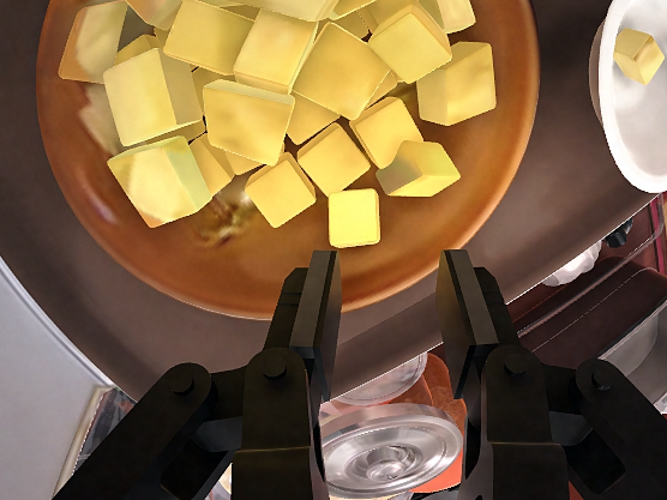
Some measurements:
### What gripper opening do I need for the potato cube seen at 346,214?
The potato cube seen at 346,214 is approximately 1.8 centimeters in width.

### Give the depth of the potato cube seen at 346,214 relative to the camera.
The camera sees the potato cube seen at 346,214 at a depth of 13.2 centimeters.

